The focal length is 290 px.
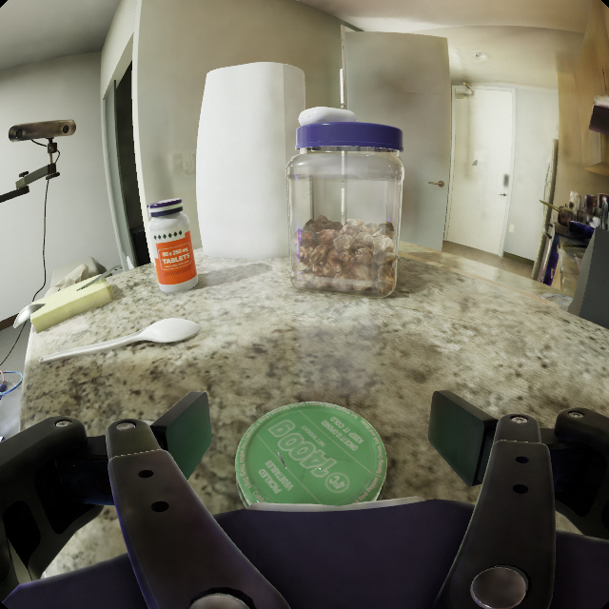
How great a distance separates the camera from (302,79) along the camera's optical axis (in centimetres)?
33.5

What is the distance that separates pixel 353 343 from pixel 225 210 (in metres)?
0.276

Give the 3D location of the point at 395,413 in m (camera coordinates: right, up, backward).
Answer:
(0.054, -0.065, -0.161)

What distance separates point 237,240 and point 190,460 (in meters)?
0.364

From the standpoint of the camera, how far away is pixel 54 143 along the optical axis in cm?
45.4

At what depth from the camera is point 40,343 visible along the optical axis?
0.725 feet

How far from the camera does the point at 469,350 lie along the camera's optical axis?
0.210m

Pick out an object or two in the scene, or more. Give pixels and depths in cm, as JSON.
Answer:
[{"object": "pill bottle", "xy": [182, 262], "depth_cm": 30.9}, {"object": "clear jar", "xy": [348, 200], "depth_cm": 25.1}, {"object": "white spoon", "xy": [154, 332], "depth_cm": 22.7}, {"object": "yellow sponge", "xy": [65, 301], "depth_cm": 26.8}]

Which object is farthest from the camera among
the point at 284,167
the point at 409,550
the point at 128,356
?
the point at 284,167

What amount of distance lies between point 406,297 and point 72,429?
299 millimetres

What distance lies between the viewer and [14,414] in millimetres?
368

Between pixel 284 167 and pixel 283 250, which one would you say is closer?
pixel 284 167

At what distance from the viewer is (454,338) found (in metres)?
0.227

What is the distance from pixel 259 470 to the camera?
114 mm

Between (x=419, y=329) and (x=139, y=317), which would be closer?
(x=419, y=329)

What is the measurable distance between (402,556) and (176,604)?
0.027 meters

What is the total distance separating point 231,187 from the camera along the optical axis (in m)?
0.373

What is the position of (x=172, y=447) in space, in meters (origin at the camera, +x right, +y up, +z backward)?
(-0.036, -0.039, -0.068)
